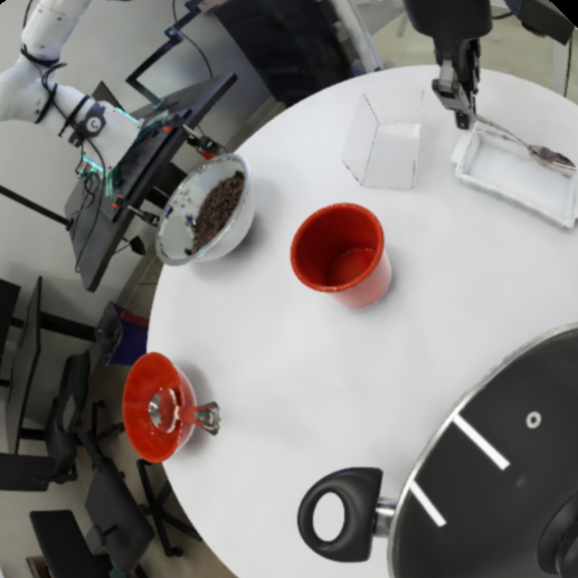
1. How far off is the clear box located at (386, 129) from whoever took this picture? (in mm) Write numbers in words.
Three hundred sixty-nine millimetres
2. Which is nearer in depth, the red cup located at (330, 247) or the silver bowl located at (173, 233)?
The red cup
3. Please tell me the depth of the black pot located at (373, 520) as seen from the camera. (in mm) Write numbers in words.
One hundred forty millimetres
4. is the small spoon located at (565, 168) nearer to camera compared to pixel (300, 51)
Yes
5. Not the pixel distance, the real one: how far is the silver bowl located at (173, 233) from the small spoon located at (565, 168)? (in mm) Write numbers in words.
Five hundred seventy-one millimetres
6. Relative to the camera, is pixel (193, 70) farther off than pixel (206, 218)?
Yes
7. Tell me the distance between the camera and pixel (223, 330). (in mm) Write numbers in words.
Three hundred ninety-one millimetres
8. the depth at pixel (363, 529)? (in mm) Write numbers in words.
One hundred thirty-four millimetres
